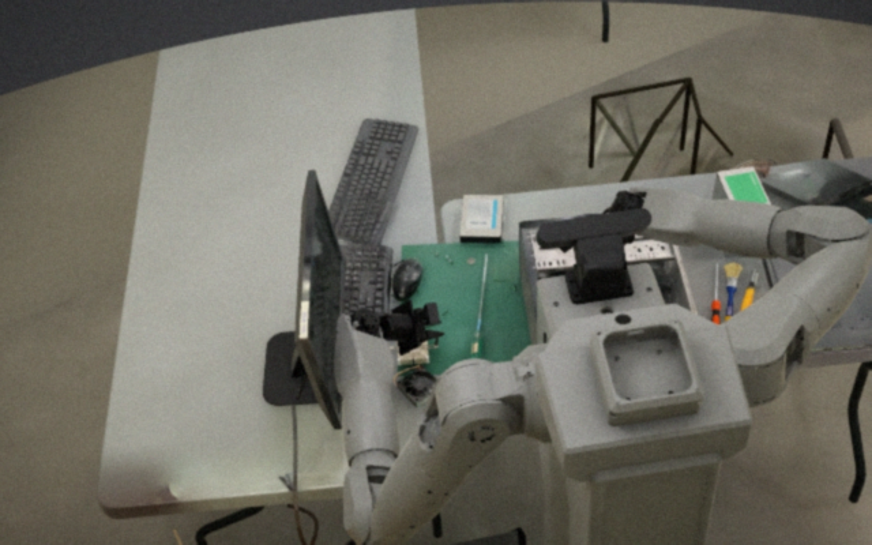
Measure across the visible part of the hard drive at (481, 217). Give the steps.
Actual size ≈ 10.0 cm
Endpoints: (462, 217), (502, 219)
Size in the image = √((502 − 462)² + (219 − 217)²) = 40 px
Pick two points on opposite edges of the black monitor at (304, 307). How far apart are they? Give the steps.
Actual size ≈ 50.0 cm
Endpoints: (302, 404), (307, 175)
Size in the image = √((307 − 302)² + (404 − 175)²) = 229 px
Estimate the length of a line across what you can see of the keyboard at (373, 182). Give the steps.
Actual size ≈ 15.0 cm
Endpoints: (343, 172), (397, 190)
Size in the image = √((397 − 343)² + (190 − 172)²) = 57 px
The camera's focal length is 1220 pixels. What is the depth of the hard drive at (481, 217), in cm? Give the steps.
Distance from the camera = focal length × actual size ÷ size in the image = 1220 × 10.0 ÷ 40 = 305.0 cm
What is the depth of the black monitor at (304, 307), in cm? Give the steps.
Distance from the camera = focal length × actual size ÷ size in the image = 1220 × 50.0 ÷ 229 = 266.4 cm
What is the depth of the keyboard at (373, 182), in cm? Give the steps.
Distance from the camera = focal length × actual size ÷ size in the image = 1220 × 15.0 ÷ 57 = 321.1 cm
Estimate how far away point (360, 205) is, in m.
3.037
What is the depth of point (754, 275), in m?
2.810
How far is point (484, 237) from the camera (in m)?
2.935
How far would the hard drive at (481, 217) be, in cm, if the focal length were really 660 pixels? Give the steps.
Distance from the camera = focal length × actual size ÷ size in the image = 660 × 10.0 ÷ 40 = 165.0 cm
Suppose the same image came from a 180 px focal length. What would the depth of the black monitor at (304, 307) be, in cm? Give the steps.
Distance from the camera = focal length × actual size ÷ size in the image = 180 × 50.0 ÷ 229 = 39.3 cm
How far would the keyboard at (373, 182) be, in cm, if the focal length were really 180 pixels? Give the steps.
Distance from the camera = focal length × actual size ÷ size in the image = 180 × 15.0 ÷ 57 = 47.4 cm
